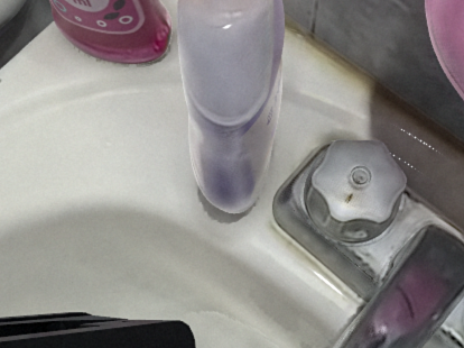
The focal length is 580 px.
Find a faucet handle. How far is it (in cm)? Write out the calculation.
Position in the image: (356, 170)
Edge pixels: (321, 232), (388, 150)
Span in the image = √((388 - 321)² + (232 - 150)²) = 106 px
True span ≈ 5.1 cm
Distance from the camera = focal length · true span / span in the image = 580 · 5.1 / 106 = 27.9 cm
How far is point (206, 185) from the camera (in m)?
0.259
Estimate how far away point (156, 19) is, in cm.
31.5
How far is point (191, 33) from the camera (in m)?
0.175
